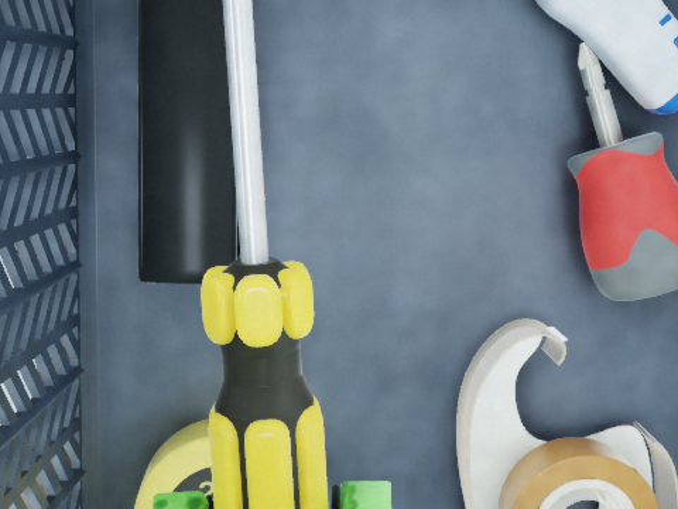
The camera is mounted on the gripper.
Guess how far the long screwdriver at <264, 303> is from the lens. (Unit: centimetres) 12.7 centimetres
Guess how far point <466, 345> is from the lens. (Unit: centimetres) 31.3 centimetres
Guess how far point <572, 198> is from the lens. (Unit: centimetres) 30.7 centimetres
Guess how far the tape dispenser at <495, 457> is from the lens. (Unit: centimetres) 31.2 centimetres
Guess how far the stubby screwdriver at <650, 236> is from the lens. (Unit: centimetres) 27.2 centimetres
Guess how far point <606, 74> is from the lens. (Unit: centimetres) 30.1 centimetres
